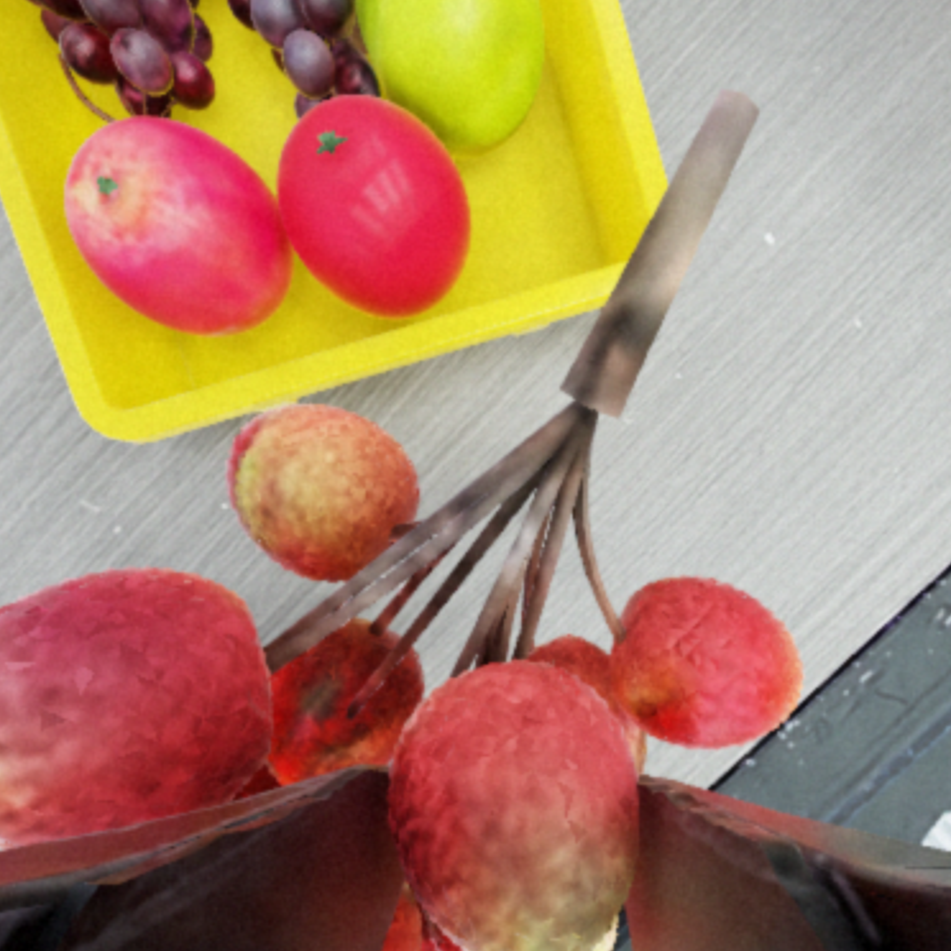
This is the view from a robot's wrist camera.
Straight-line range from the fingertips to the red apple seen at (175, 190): 24 cm.
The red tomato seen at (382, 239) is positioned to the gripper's left.
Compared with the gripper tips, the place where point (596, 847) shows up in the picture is lower.
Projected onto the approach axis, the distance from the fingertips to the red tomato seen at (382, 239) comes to 18 cm.
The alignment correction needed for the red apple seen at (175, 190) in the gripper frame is 13 cm left and 9 cm up.
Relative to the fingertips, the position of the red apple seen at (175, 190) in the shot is higher.
